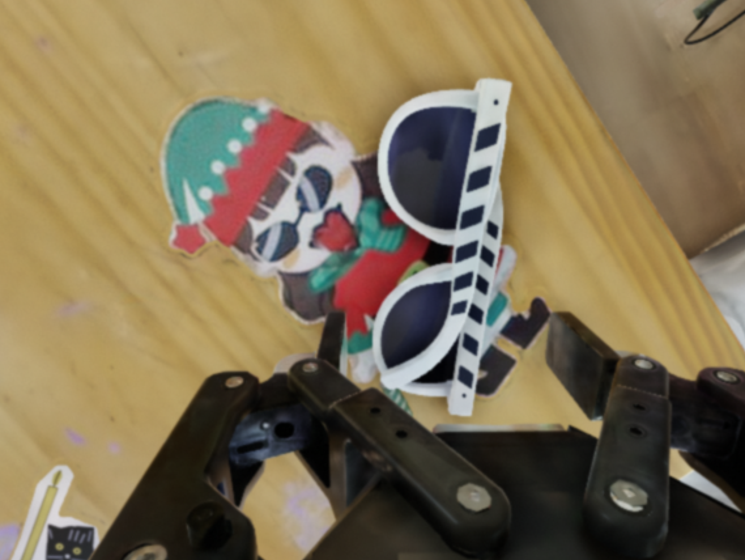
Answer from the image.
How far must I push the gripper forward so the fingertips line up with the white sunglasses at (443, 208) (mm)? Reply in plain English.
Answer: Still 7 millimeters.
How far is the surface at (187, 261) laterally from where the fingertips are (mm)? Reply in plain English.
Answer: Probably 101 millimeters to the left.
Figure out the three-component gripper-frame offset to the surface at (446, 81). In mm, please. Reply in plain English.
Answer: It needs 1 millimeter to the right, 90 millimeters up and 25 millimeters forward.
